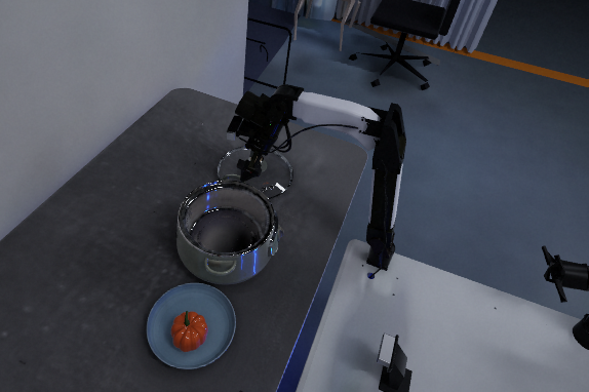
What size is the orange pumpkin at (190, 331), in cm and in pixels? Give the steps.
Physical size ≈ 7.8 cm
Opposite edges: (171, 331), (208, 331)
Apparent size = 208 − 171 = 37 px
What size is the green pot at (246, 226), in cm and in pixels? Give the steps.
Physical size ≈ 26.7 cm
Opposite edges: (202, 184), (250, 279)
Apparent size = √((250 − 202)² + (279 − 184)²) = 106 px
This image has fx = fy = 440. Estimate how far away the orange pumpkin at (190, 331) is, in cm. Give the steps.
Depth = focal length × physical size / apparent size = 440 × 7.8 / 37 = 92.8 cm
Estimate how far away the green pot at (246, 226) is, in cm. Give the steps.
Depth = focal length × physical size / apparent size = 440 × 26.7 / 106 = 110.8 cm
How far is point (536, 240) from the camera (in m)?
2.228
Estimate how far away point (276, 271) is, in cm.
111.8
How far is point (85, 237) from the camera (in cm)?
115.0
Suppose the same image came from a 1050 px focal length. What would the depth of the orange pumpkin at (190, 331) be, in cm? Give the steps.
Depth = focal length × physical size / apparent size = 1050 × 7.8 / 37 = 221.4 cm
